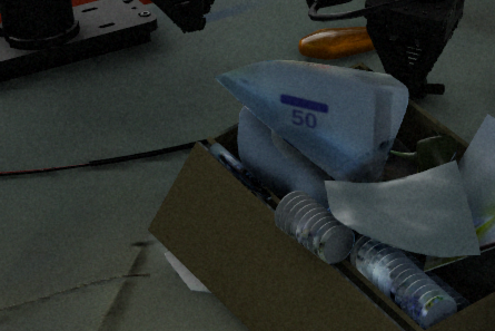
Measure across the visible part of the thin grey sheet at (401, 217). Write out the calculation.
Physical size ≈ 8.1 cm
Edge pixels: (347, 226), (469, 207)
Apparent size = √((469 - 347)² + (226 - 207)²) = 123 px
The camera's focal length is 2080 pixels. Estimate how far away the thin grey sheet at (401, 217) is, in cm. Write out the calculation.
Distance = focal length · physical size / apparent size = 2080 · 8.1 / 123 = 137.0 cm
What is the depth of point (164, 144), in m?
1.688
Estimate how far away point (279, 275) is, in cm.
141.2
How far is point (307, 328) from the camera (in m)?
1.382
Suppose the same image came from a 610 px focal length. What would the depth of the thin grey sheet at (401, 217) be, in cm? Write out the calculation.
Distance = focal length · physical size / apparent size = 610 · 8.1 / 123 = 40.2 cm
